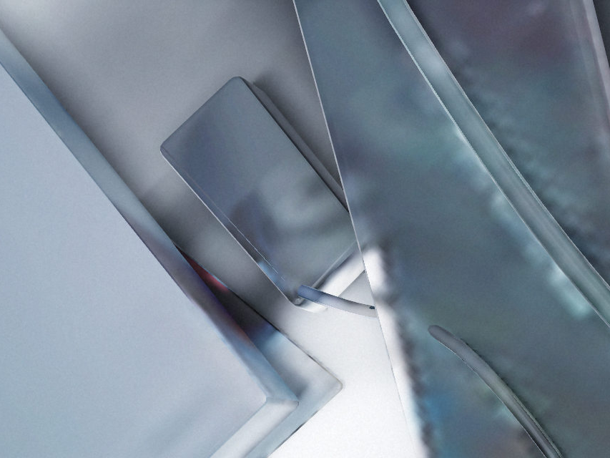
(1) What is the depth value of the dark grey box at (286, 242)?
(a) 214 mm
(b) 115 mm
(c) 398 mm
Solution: (c)
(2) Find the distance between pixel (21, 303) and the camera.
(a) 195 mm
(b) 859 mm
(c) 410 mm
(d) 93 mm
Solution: (c)
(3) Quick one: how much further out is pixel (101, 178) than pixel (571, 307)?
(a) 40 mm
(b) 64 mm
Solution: (b)
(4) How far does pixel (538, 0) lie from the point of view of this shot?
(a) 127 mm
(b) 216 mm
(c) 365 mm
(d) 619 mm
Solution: (c)
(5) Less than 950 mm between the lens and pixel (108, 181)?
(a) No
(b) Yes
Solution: (b)
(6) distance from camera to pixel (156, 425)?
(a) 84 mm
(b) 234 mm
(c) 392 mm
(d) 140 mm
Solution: (c)
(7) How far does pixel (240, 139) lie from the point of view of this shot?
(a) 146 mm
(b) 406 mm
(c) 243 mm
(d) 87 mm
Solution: (b)
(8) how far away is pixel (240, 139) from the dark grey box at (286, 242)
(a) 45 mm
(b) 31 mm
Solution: (b)
